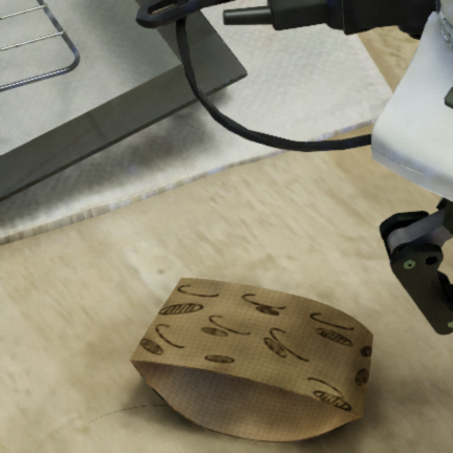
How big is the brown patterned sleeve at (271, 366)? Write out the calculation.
Real size ≈ 11.1 cm
Opposite edges: (140, 340), (366, 386)
Size in pixels = √((366 − 140)² + (386 − 340)²) = 231 px
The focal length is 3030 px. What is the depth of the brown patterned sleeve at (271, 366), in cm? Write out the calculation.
Depth = focal length × real size / size in pixels = 3030 × 11.1 / 231 = 145.6 cm
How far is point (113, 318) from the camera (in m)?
1.522
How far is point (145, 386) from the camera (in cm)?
148.9
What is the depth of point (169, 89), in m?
1.565
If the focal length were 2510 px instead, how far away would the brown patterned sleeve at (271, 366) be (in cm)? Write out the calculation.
Depth = focal length × real size / size in pixels = 2510 × 11.1 / 231 = 120.6 cm
